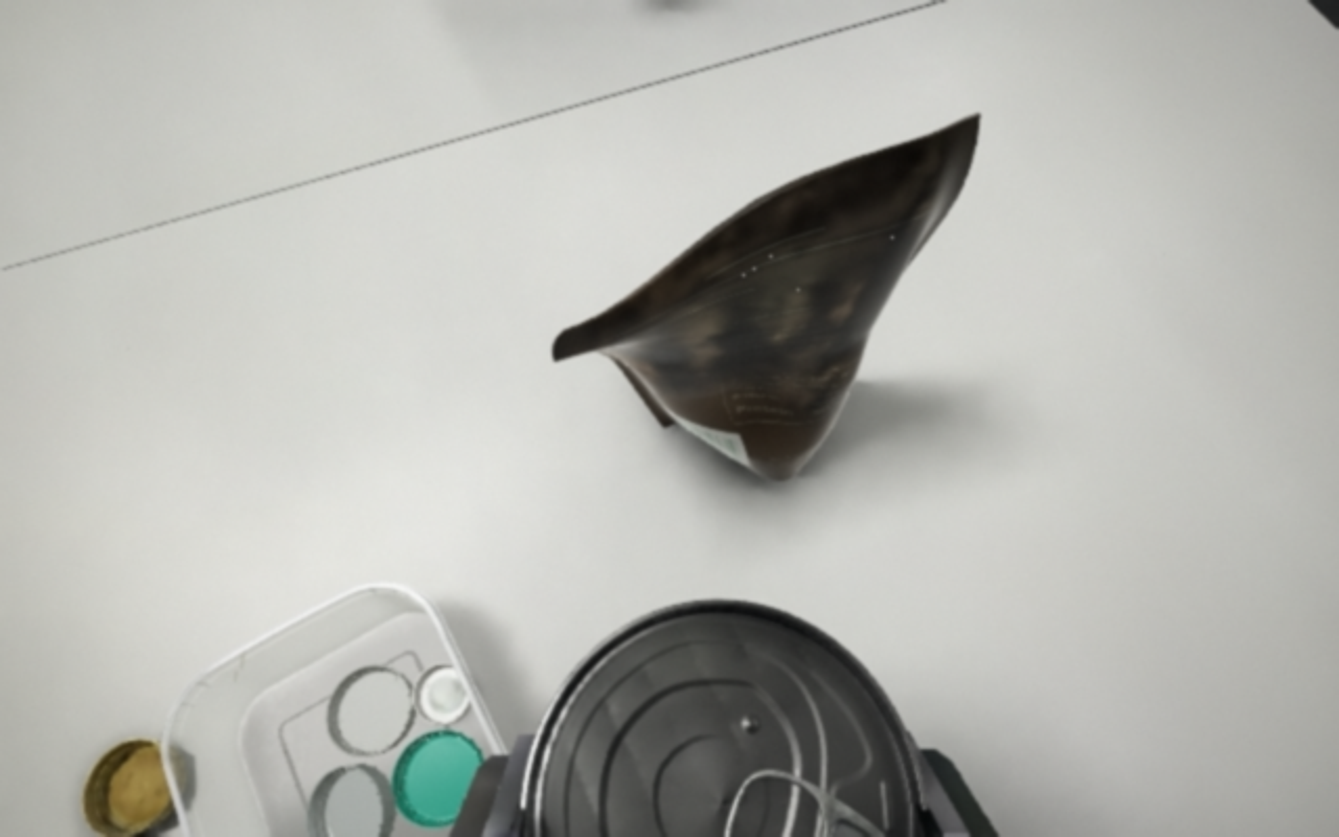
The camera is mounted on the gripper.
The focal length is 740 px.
[request] What's the grasp width for the white cap at column 358, row 722, in centimeters?
[reply] 4
[request] Using depth, how far is the dark brown pointed bag at column 825, row 256 from the white cap at column 358, row 722, in centimeters?
[reply] 30
